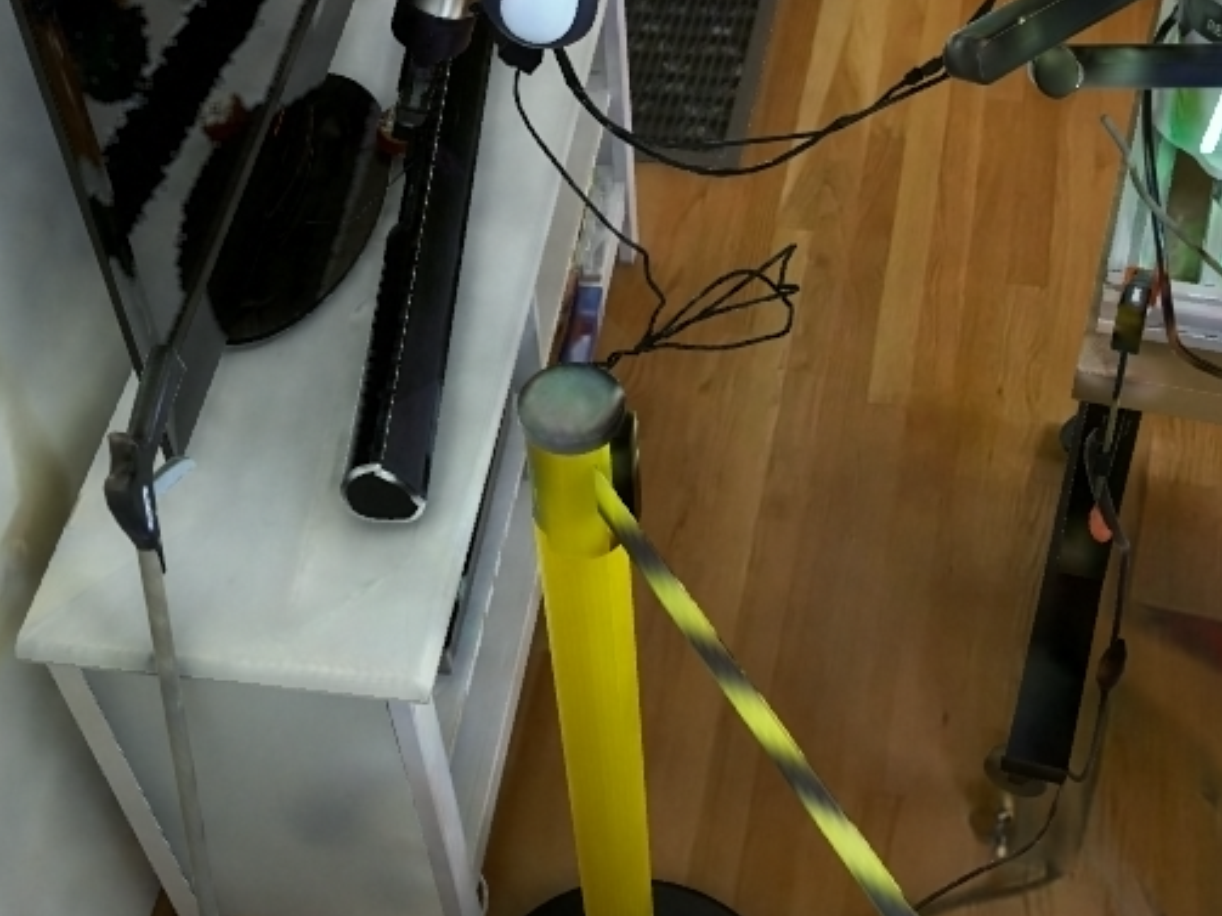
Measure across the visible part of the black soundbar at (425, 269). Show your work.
True span ≈ 7.6 cm
Opposite edges: (381, 262), (458, 274)
Span in pixels = sqrt((458 - 381)^2 + (274 - 262)^2) = 78 px
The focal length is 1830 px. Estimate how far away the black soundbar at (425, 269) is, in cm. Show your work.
Distance from the camera = focal length * true span / span in pixels = 1830 * 7.6 / 78 = 178.3 cm
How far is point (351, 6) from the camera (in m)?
2.027
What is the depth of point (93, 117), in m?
1.383
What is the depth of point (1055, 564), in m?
2.129
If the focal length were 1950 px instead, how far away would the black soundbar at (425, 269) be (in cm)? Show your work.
Distance from the camera = focal length * true span / span in pixels = 1950 * 7.6 / 78 = 190.0 cm
